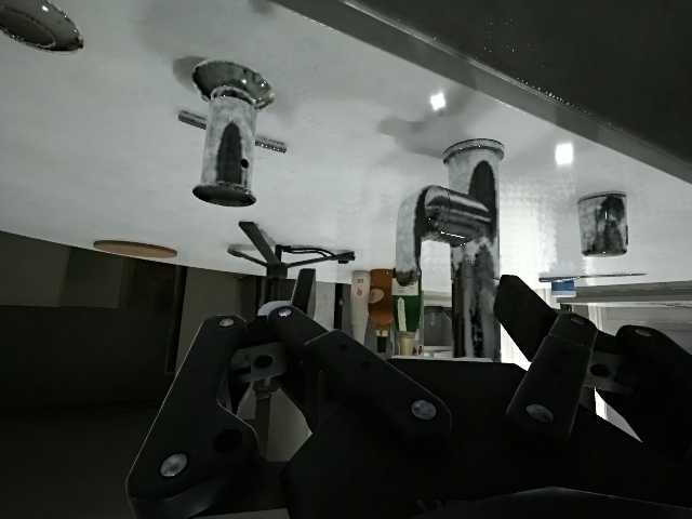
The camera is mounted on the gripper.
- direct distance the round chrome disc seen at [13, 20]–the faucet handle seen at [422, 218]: 25.3 cm.
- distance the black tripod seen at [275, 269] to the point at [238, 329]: 60.3 cm.
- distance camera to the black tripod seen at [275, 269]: 69.7 cm.
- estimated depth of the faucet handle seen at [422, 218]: 24.5 cm.
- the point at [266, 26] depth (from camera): 17.3 cm.
